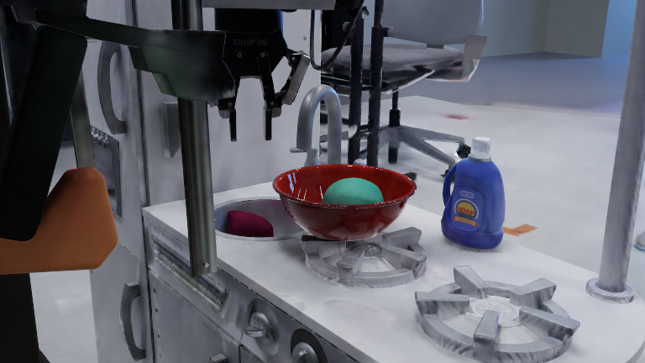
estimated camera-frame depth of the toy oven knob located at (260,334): 64.3 cm
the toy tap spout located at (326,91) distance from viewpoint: 82.1 cm
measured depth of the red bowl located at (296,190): 75.7 cm
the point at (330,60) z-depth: 69.9 cm
